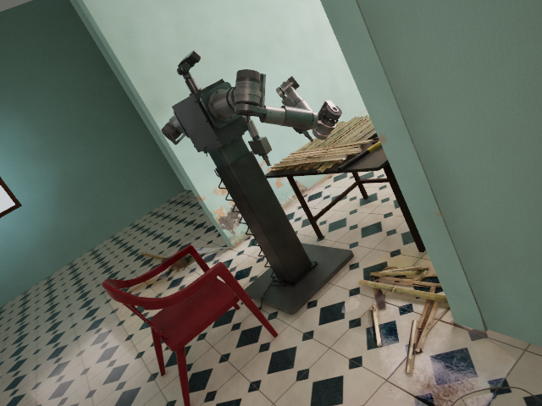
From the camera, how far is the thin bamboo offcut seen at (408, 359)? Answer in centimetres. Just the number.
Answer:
138
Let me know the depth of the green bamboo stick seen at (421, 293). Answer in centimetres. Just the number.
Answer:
162
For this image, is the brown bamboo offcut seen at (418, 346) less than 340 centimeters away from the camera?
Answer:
yes
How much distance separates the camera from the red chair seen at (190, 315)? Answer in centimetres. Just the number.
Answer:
181
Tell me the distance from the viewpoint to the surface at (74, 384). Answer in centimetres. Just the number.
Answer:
237
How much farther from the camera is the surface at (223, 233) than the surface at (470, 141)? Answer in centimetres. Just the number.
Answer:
208
